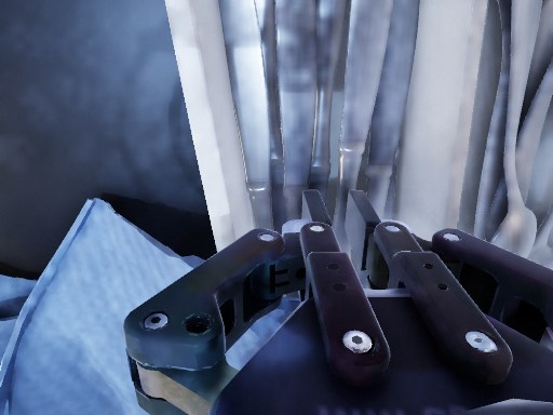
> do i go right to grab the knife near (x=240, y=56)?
no
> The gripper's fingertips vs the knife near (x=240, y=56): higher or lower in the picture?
lower
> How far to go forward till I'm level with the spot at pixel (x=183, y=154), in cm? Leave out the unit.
2.0
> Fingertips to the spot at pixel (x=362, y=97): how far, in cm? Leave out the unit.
5.3
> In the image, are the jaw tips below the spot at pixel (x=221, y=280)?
no
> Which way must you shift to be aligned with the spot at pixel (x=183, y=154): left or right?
left
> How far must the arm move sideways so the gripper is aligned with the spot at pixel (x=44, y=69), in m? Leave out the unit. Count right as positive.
-0.131
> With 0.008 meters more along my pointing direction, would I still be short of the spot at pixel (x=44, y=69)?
yes
